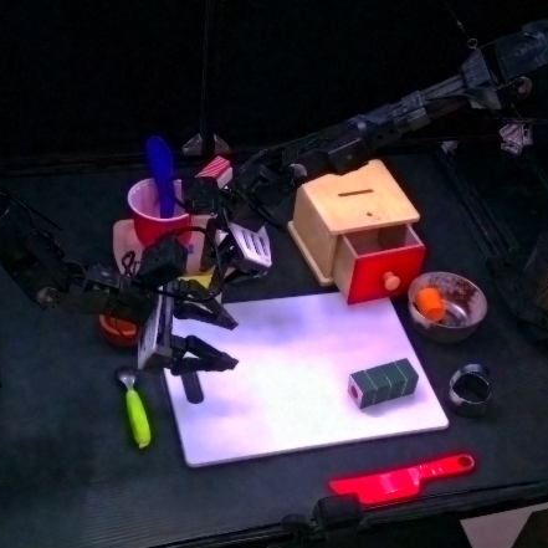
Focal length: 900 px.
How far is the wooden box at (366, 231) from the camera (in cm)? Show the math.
Actual span ≈ 18.5 cm
Edges: (308, 265), (412, 205)
Span in the image = √((412 - 308)² + (265 - 205)²) = 120 px
Depth = focal length · actual span / span in the image = 900 · 18.5 / 120 = 138.8 cm
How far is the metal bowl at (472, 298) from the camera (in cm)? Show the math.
Actual span ≈ 12.1 cm
Edges: (407, 307), (486, 307)
Span in the image = 486 - 407 = 79 px
Depth = focal length · actual span / span in the image = 900 · 12.1 / 79 = 137.8 cm
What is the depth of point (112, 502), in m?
1.079
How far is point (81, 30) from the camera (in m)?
1.315
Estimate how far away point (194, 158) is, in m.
1.518
